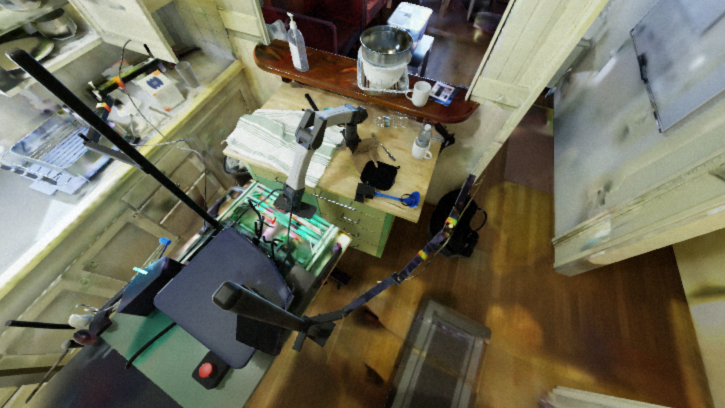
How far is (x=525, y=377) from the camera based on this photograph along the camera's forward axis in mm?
1652

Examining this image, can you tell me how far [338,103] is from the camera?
60.06 inches

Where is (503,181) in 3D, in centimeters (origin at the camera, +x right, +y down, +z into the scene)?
(135.9, -22.0, 240.4)

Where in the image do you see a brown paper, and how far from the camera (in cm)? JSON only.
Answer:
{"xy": [368, 145], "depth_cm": 135.8}

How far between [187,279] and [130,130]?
1.040 meters

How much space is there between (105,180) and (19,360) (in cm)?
84.6

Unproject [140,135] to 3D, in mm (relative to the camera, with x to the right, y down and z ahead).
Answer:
(-1183, -368, 1362)

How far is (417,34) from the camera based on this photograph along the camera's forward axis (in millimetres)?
2389

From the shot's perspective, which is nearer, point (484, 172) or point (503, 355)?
point (503, 355)

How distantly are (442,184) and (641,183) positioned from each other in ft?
3.796

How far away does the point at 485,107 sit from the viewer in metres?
1.335

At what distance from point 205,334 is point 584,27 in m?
1.719

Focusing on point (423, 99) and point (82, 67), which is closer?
point (423, 99)

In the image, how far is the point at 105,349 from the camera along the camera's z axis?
946 mm

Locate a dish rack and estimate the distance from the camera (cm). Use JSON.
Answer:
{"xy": [59, 117], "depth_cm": 129.8}

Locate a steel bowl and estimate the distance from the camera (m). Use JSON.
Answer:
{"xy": [390, 45], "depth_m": 1.310}

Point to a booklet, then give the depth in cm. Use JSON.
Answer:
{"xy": [444, 93], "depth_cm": 135.0}

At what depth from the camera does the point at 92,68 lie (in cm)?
143.1

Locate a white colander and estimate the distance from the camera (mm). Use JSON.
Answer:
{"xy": [384, 81], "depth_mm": 1269}

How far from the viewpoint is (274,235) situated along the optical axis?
3.867 ft

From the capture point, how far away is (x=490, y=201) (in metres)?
2.292

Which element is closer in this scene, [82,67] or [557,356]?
[82,67]
